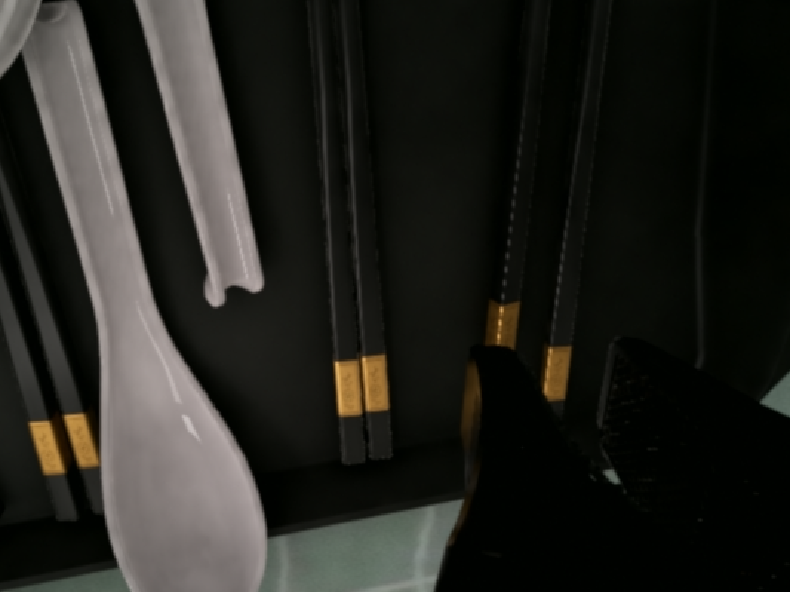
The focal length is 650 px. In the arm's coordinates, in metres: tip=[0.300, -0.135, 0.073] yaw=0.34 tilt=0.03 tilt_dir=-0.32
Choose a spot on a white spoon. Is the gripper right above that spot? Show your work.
White spoon: at (202, 137)
Going straight down, the gripper lands at: (485, 275)
Offset right in the picture ~ -0.070 m
Offset up in the picture ~ 0.039 m
Picture right, in the arm's axes = (cos(yaw), sin(yaw)) = (cos(0.34), sin(0.34)) = (0.943, 0.333)
Picture up, in the arm's axes = (-sin(yaw), cos(yaw)) = (-0.333, 0.943)
Move = offset right * picture right + offset up * picture up = -0.070 * (0.943, 0.333) + 0.039 * (-0.333, 0.943) = (-0.079, 0.013) m
Target = tip + move = (0.300, -0.135) + (-0.079, 0.013) = (0.221, -0.122) m
Distance to move = sqrt((-0.079)**2 + 0.013**2) = 0.080 m
Lined up (within 0.02 m)? 0.080 >= 0.02, so no
